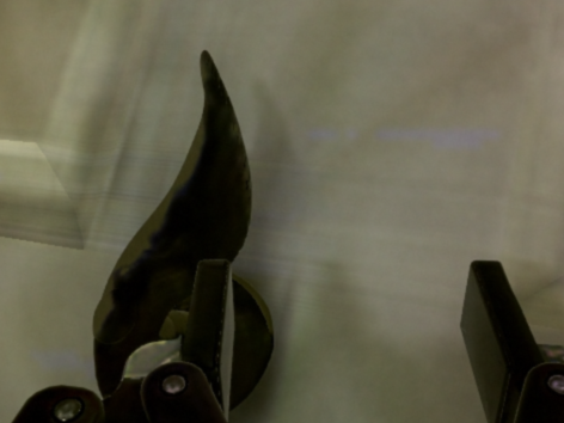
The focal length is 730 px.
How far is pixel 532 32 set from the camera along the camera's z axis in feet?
0.888

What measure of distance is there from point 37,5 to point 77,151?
0.299ft

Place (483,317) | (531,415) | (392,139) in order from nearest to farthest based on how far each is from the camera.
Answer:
(531,415) < (483,317) < (392,139)

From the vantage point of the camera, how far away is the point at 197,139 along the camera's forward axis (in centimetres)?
24.3

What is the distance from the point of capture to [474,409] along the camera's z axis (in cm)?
23.6

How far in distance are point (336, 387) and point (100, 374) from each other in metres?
0.081

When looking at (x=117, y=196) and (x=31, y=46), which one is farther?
(x=31, y=46)

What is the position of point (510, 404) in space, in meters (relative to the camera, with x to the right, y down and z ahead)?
(0.045, 0.038, 0.144)

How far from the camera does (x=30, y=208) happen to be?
0.348 m

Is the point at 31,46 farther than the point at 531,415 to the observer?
Yes

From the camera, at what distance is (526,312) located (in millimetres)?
242

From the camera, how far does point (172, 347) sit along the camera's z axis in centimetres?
14.9

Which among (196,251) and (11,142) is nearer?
(196,251)

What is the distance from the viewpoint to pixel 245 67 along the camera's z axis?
31.6cm

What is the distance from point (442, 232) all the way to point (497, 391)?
0.117m

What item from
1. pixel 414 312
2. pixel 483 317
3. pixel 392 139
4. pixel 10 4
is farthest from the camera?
pixel 10 4

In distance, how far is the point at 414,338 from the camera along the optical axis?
25.1cm

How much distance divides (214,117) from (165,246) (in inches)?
1.79

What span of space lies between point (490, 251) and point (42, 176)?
0.700ft

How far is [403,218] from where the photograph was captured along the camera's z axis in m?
0.266

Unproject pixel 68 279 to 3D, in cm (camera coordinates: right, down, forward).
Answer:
(-9.2, 2.9, 31.5)

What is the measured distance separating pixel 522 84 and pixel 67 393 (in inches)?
7.94

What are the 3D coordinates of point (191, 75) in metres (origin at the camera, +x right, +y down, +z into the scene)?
(-0.040, -0.061, 0.326)
